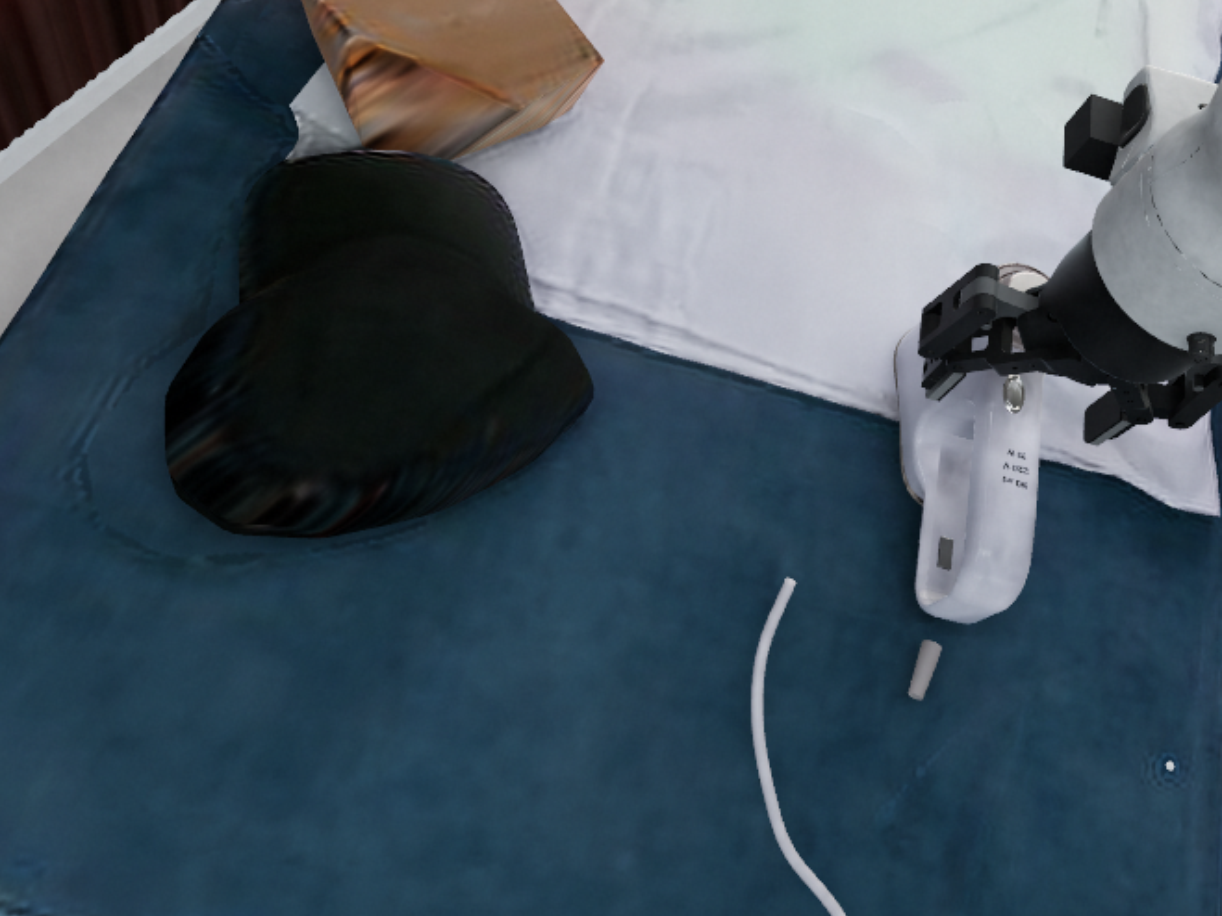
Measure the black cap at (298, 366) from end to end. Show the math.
Real size ≈ 21.7 cm
Endpoints: (165, 431), (524, 257)
Size in pixels = √((524 - 165)² + (431 - 257)²) = 399 px
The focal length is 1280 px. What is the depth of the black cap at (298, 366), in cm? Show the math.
Depth = focal length × real size / size in pixels = 1280 × 21.7 / 399 = 69.6 cm
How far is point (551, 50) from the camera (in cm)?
75.6
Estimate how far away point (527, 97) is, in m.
0.740
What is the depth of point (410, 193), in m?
0.725
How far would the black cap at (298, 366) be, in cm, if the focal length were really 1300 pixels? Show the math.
Depth = focal length × real size / size in pixels = 1300 × 21.7 / 399 = 70.7 cm
